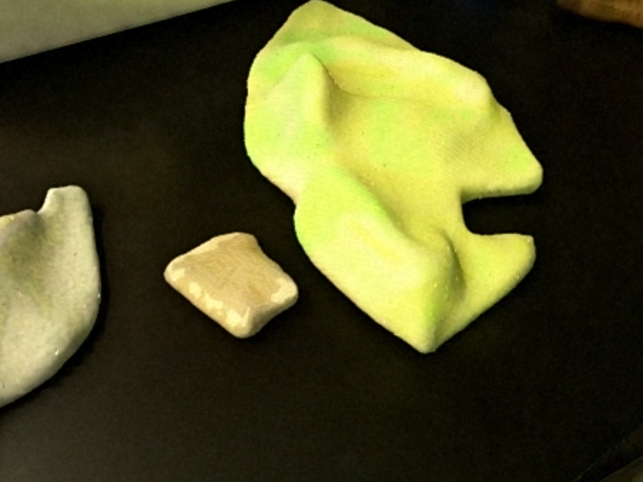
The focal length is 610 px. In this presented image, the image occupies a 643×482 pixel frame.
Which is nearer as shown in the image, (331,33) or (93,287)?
(93,287)

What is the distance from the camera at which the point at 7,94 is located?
1.348 ft

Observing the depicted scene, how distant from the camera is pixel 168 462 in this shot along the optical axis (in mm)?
289

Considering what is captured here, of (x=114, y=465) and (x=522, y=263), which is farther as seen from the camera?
(x=522, y=263)

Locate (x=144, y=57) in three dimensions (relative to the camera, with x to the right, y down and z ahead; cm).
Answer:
(-10.9, -11.8, 44.0)

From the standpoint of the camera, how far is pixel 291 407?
1.003 ft

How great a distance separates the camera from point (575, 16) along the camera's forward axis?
1.702 ft

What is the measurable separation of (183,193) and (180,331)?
0.089 meters

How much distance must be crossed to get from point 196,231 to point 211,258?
2.8cm

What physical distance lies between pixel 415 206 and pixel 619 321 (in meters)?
0.145

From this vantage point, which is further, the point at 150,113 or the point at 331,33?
the point at 331,33

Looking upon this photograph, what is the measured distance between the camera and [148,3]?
432mm

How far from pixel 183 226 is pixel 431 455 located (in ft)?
0.612

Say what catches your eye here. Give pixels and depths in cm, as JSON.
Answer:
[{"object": "yellow-green cloth", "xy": [428, 150], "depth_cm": 37.2}]

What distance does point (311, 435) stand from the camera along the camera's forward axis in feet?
0.977

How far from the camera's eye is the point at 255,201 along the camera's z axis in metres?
0.378

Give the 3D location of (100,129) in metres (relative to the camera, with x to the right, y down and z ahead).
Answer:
(-0.124, -0.064, 0.401)

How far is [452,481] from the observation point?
0.286m
